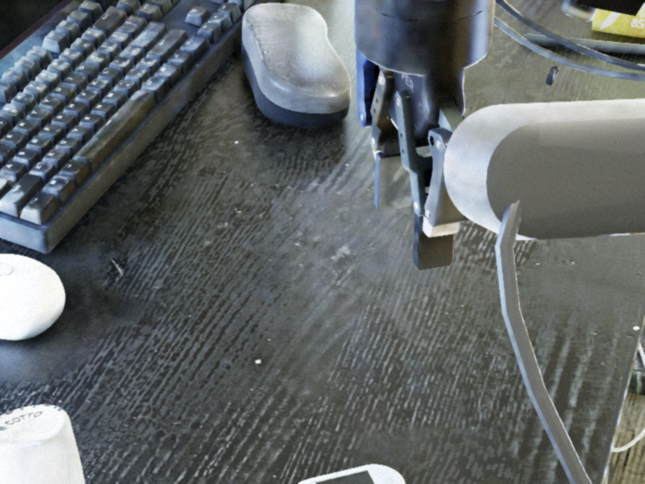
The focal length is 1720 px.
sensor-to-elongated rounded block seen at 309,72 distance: 4.5 feet
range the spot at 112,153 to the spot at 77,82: 0.3 feet
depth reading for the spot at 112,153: 4.3 feet
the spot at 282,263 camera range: 4.0 feet
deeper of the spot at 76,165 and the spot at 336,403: the spot at 76,165
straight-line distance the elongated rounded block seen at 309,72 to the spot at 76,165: 0.7 feet
